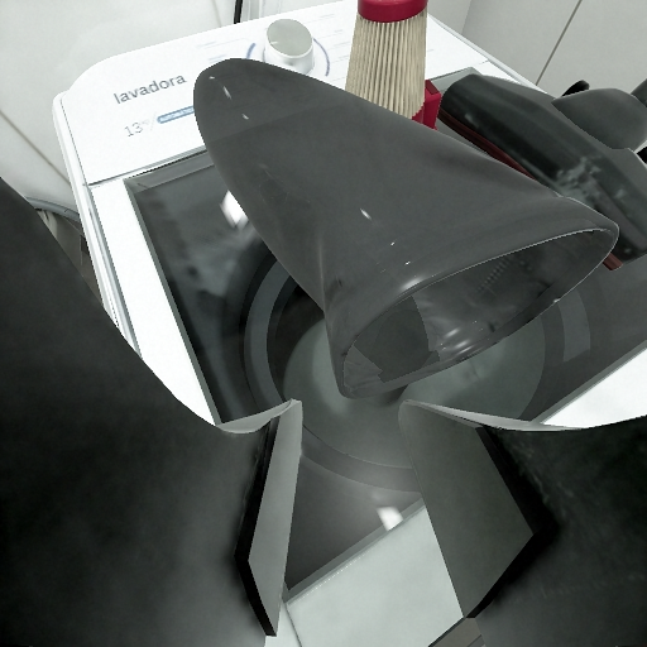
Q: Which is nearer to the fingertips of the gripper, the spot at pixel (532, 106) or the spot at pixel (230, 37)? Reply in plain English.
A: The spot at pixel (532, 106) is closer.
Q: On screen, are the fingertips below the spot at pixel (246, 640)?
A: No.
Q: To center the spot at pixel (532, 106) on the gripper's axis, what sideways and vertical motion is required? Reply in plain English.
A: Aligning the claw with the spot at pixel (532, 106) in the gripper's frame takes 18.8 cm right and 14.4 cm up.
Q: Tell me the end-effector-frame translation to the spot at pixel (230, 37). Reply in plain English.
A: In gripper coordinates, the offset from the fingertips to the spot at pixel (230, 37) is 12.3 cm left, 23.1 cm up and 35.4 cm forward.
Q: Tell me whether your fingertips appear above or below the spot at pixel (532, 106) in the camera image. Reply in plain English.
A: In the camera image, the fingertips are below the spot at pixel (532, 106).
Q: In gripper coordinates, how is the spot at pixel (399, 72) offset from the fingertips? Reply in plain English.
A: Head 4.9 cm right, 15.7 cm up and 19.2 cm forward.
